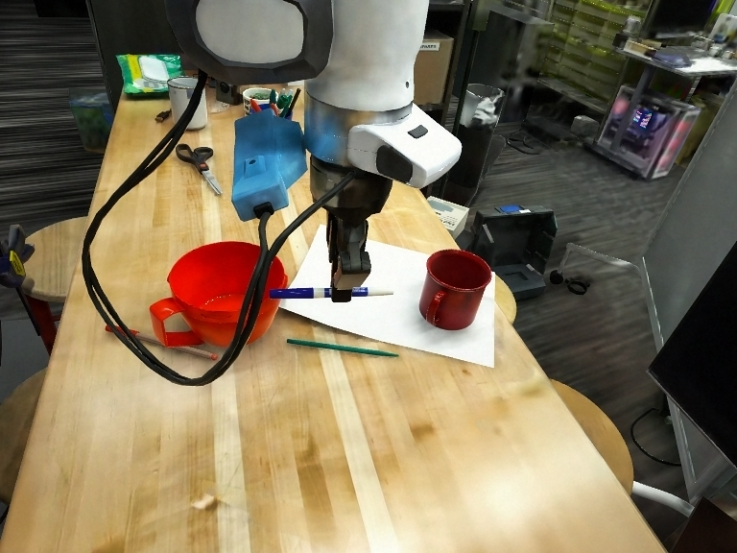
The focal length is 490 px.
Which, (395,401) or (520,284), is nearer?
(395,401)

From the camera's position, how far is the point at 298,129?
0.42 meters

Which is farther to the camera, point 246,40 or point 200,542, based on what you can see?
point 200,542

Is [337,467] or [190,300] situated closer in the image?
[337,467]

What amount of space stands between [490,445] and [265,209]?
0.37 meters

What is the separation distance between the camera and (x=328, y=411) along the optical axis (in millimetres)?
559

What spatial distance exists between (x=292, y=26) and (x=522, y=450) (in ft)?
1.56

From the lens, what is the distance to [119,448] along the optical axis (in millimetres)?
498

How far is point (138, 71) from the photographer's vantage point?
4.026 feet

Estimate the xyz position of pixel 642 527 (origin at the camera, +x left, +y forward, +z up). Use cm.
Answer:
(-27.4, 49.2, -25.1)

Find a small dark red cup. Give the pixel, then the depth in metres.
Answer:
(446, 291), 0.636 metres

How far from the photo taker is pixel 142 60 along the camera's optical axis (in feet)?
4.14

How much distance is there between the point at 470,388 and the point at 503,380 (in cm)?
4.7

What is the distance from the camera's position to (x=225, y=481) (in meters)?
0.48

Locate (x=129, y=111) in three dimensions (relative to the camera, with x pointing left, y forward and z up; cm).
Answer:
(54.8, 112.5, 37.7)

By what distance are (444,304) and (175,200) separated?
0.52 metres

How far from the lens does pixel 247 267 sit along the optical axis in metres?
0.67

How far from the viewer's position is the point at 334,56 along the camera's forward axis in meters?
0.34
